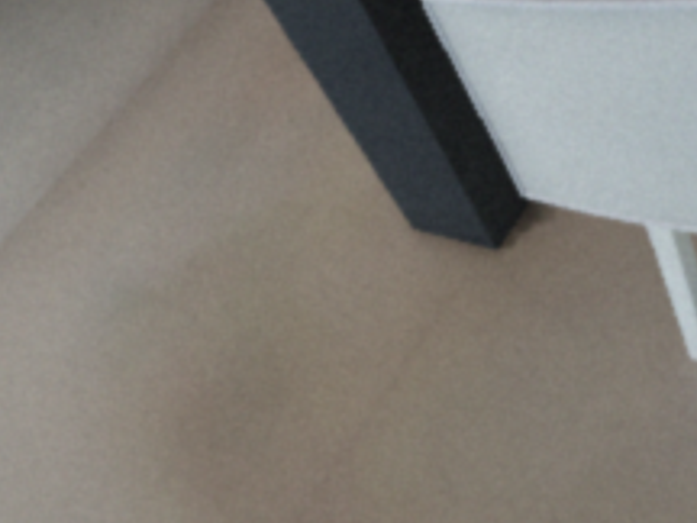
Judging from the image, how far is the spot at pixel x=317, y=408 from the spot at pixel x=224, y=8, in mm? Just the number.
1342

Checking: how far is the spot at pixel x=514, y=27 from my camera right now, in mm? Just the number.
352

Is it the case that the spot at pixel x=133, y=72 lies farther from the camera than the spot at pixel x=317, y=408? (yes/no)
Yes.

